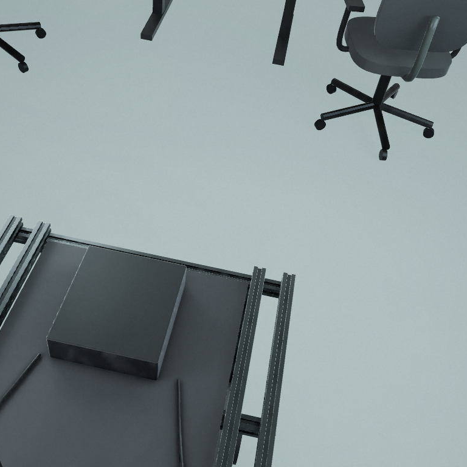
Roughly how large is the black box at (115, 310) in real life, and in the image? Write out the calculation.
Actual size ≈ 26.8 cm
Opposite edges: (102, 369), (128, 253)
Size in pixels = √((128 - 102)² + (369 - 253)²) = 119 px
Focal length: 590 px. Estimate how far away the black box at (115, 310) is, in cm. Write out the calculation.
Distance from the camera = focal length × actual size / size in pixels = 590 × 26.8 / 119 = 132.9 cm
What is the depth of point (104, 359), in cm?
119.5
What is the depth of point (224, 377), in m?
1.241
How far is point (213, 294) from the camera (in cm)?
138.5
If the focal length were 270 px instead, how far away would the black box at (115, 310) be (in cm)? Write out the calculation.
Distance from the camera = focal length × actual size / size in pixels = 270 × 26.8 / 119 = 60.8 cm
